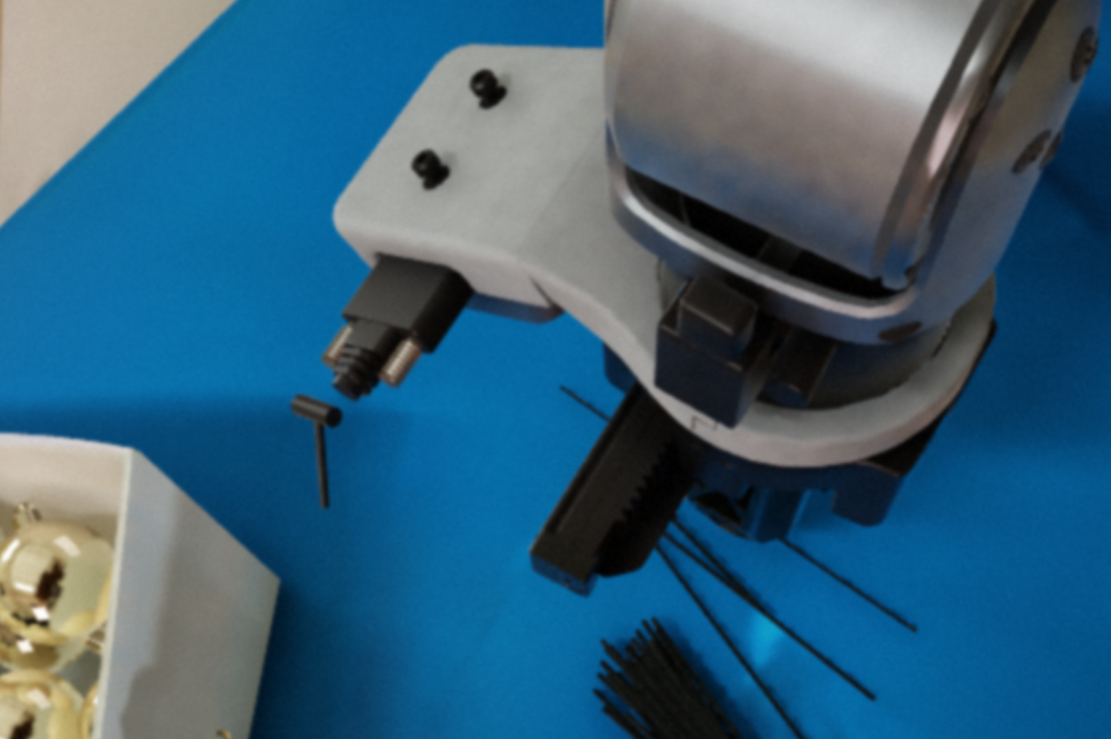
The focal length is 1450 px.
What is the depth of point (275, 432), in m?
0.415
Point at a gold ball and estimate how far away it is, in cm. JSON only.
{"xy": [52, 573], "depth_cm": 34.5}
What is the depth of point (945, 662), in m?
0.327
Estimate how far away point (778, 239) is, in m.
0.217
